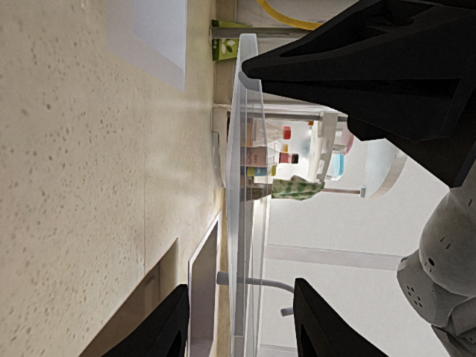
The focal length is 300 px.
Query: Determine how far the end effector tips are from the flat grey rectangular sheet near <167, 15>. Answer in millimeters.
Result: 428 millimeters
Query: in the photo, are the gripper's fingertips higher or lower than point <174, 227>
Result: lower
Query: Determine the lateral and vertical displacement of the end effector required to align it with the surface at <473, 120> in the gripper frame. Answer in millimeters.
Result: 99 millimeters to the right; 53 millimeters up
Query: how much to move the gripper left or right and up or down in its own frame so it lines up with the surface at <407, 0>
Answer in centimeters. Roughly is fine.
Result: 7 centimeters to the right; 10 centimeters up
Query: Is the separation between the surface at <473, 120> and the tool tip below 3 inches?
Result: nope
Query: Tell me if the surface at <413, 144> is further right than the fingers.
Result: yep
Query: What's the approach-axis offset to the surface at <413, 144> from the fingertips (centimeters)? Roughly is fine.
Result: 8 centimeters
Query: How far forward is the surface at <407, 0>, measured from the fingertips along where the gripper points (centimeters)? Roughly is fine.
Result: 7 centimeters
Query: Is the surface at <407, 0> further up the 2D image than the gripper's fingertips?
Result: yep
